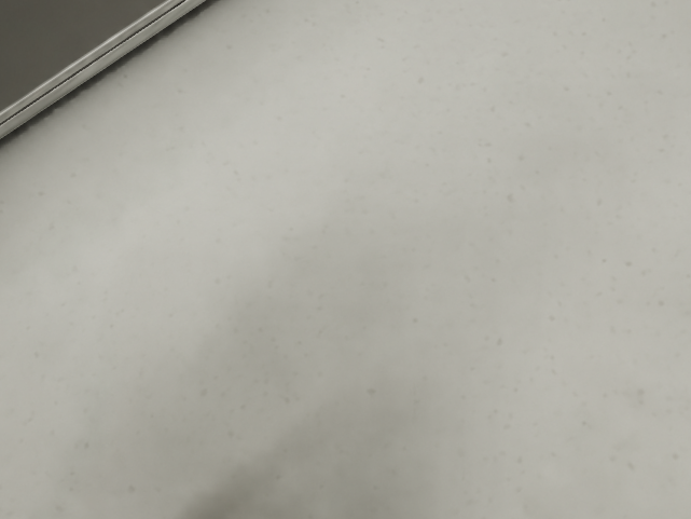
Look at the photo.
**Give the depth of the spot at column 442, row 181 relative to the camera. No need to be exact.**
29 cm.

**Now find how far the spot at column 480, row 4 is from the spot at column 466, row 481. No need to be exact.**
19 cm.

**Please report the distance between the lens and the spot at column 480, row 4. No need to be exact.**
31 cm.

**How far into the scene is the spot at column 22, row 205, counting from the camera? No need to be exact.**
31 cm.

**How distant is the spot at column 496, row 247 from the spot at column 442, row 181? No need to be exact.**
3 cm.

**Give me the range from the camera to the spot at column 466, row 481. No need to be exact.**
25 cm.

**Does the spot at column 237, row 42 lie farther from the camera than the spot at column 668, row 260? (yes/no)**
Yes.

